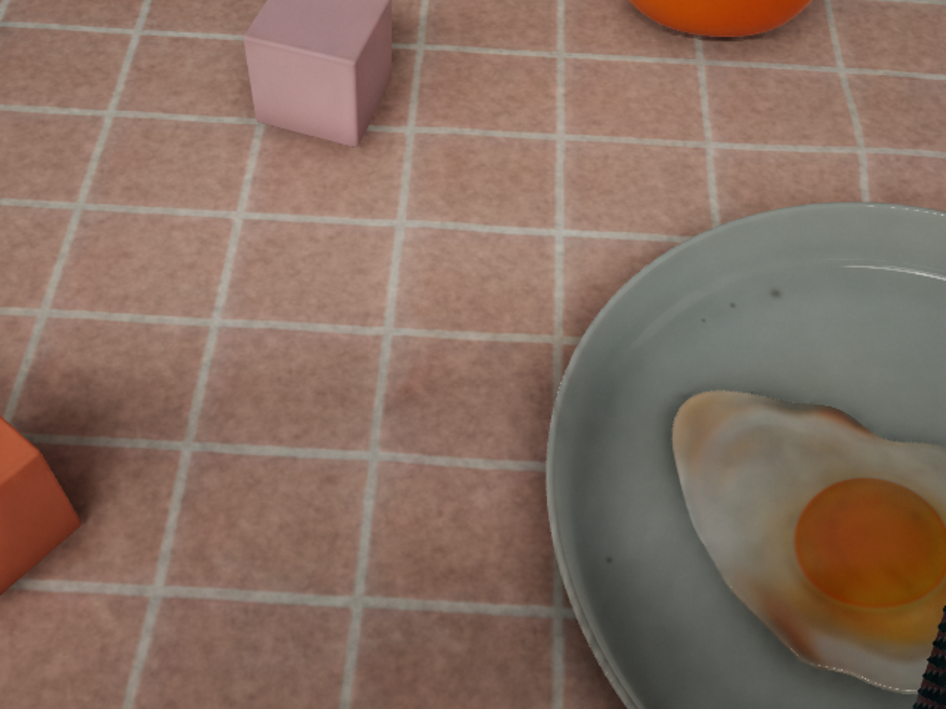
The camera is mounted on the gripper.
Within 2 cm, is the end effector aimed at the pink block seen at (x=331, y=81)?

No

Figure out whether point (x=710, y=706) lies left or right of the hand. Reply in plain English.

Relative to my fingers, point (x=710, y=706) is on my right.

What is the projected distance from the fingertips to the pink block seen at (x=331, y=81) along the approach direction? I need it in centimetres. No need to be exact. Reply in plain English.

The fingertips would draw level with the pink block seen at (x=331, y=81) after a forward move of 24 cm.

